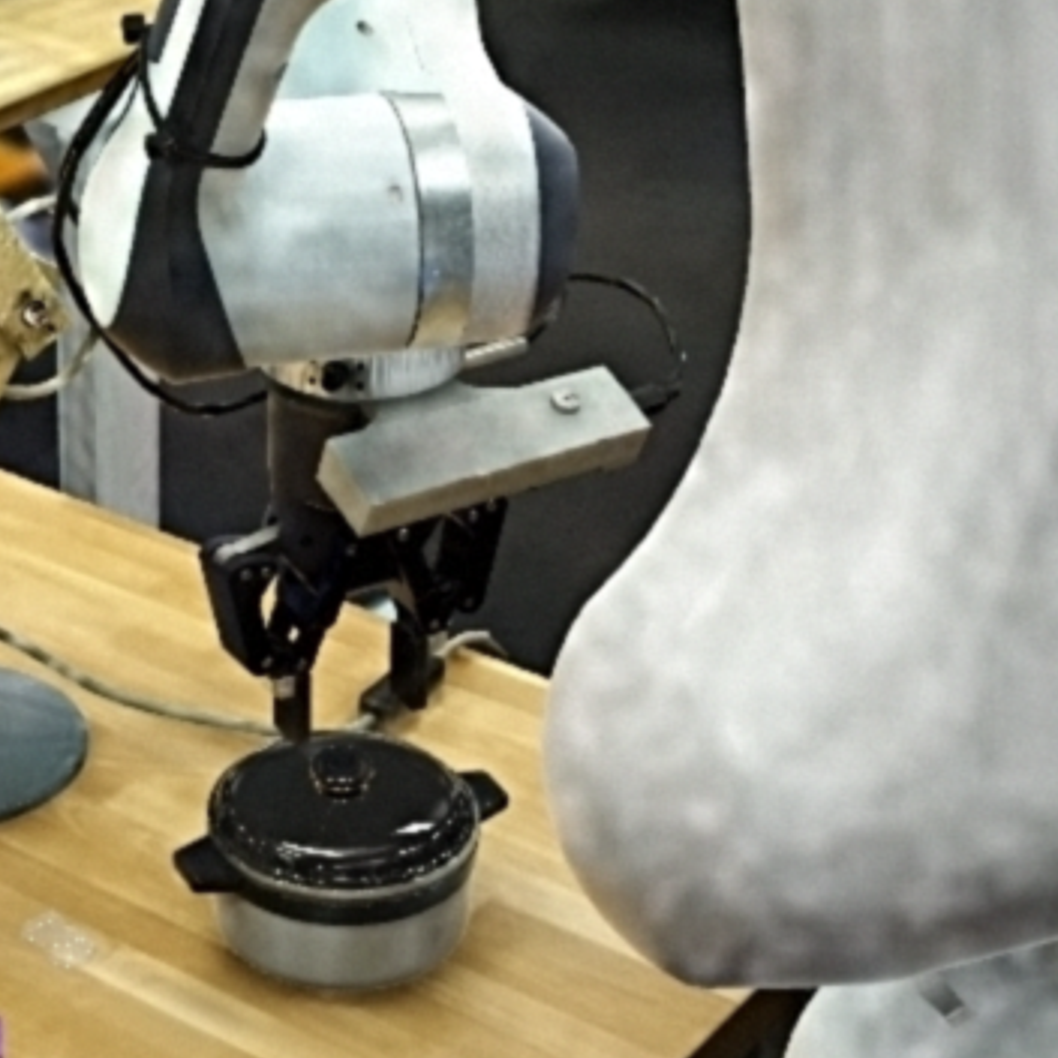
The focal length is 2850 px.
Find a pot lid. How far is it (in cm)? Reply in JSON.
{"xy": [344, 810], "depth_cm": 128.2}
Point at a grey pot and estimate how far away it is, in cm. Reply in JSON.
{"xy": [311, 924], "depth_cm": 126.3}
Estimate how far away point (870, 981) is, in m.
0.637
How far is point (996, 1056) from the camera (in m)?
0.697
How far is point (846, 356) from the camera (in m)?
0.618
